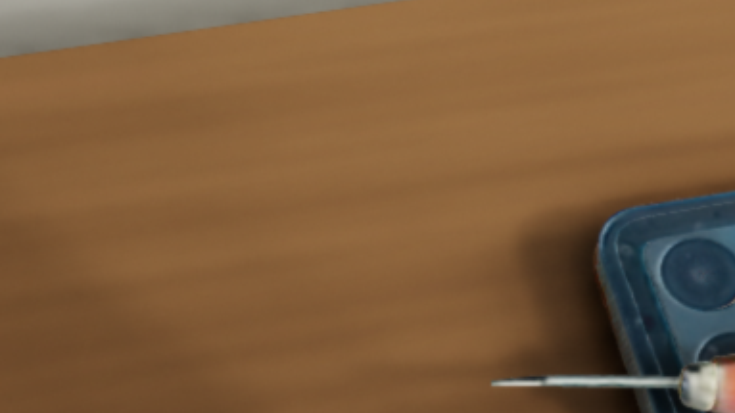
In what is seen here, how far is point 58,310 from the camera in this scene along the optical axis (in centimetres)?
27.3

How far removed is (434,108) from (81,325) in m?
0.074

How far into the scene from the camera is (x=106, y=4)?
41.5 cm

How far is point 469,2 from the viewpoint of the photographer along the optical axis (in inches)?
12.48

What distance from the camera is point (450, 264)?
0.282m

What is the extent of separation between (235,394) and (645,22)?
0.363 feet

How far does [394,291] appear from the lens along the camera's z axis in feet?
0.914

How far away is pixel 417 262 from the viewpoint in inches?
11.11

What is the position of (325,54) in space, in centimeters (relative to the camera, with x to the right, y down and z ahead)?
(-0.8, -2.8, 30.7)

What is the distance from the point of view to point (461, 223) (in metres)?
0.287

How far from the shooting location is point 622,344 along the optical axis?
10.53 inches

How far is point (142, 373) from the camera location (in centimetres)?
26.7

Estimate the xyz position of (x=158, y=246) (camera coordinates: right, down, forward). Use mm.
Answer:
(-34, 7, 281)

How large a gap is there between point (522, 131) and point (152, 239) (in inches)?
2.69

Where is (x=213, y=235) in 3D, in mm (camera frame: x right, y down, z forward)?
(-25, 5, 283)
